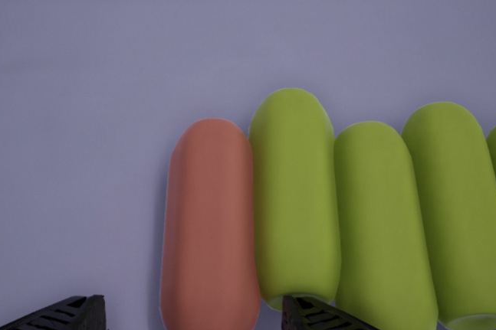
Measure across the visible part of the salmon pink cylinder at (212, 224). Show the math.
True size ≈ 1.9 cm
Opposite edges: (164, 224), (253, 224)
Size in the image = 253 - 164 = 89 px
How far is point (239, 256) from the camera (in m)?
0.122
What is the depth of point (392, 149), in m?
0.134
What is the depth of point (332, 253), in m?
0.123
